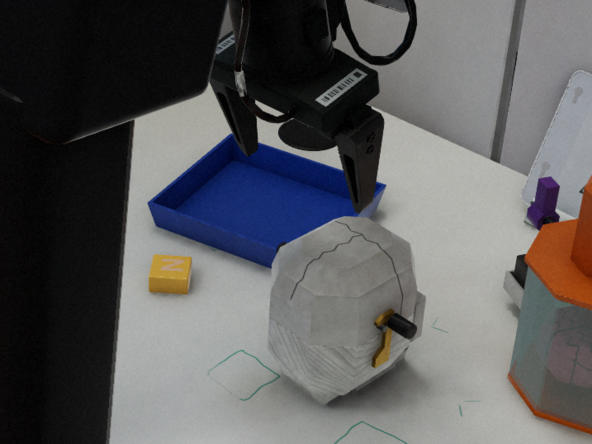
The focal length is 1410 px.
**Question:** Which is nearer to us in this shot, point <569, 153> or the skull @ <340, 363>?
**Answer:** From the camera's viewpoint, the closer of point <569, 153> and the skull @ <340, 363> is the skull @ <340, 363>.

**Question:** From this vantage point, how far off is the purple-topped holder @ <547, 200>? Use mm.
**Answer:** The depth of the purple-topped holder @ <547, 200> is 999 millimetres.

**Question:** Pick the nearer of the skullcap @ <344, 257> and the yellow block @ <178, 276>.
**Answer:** The nearer to the camera, of the skullcap @ <344, 257> and the yellow block @ <178, 276>, is the skullcap.

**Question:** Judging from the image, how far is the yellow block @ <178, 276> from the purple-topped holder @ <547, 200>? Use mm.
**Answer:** The distance separating the yellow block @ <178, 276> and the purple-topped holder @ <547, 200> is roughly 278 millimetres.

